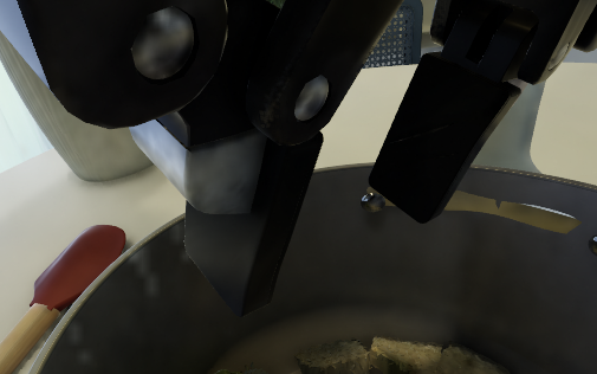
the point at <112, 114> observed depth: 2.9 centimeters
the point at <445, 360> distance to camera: 19.3 centimeters
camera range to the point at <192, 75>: 3.2 centimeters
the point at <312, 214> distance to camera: 18.8 centimeters
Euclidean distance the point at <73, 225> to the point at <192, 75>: 41.6 centimeters
